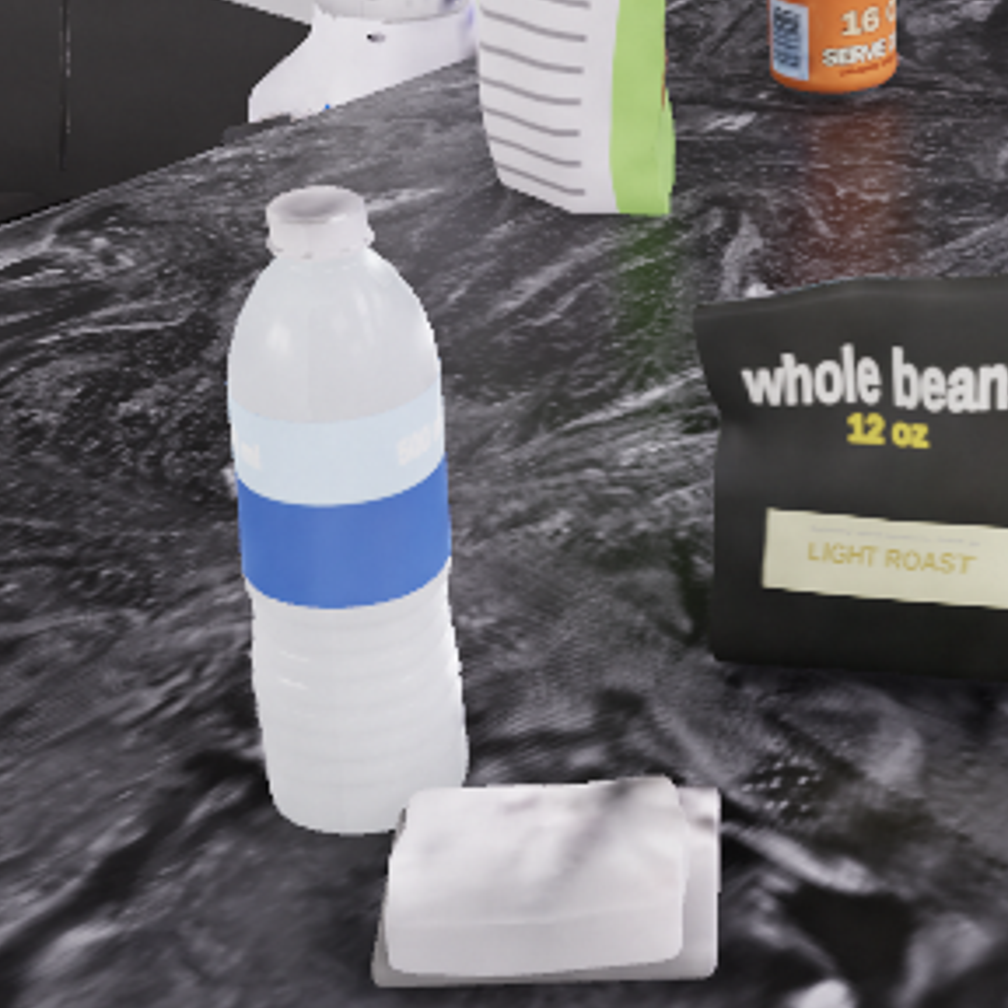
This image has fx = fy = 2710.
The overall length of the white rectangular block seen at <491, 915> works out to ten centimetres.
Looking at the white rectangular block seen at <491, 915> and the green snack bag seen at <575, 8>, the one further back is the green snack bag.
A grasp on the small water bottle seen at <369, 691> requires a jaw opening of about six centimetres.
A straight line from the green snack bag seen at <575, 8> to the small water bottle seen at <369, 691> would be fifty centimetres long.
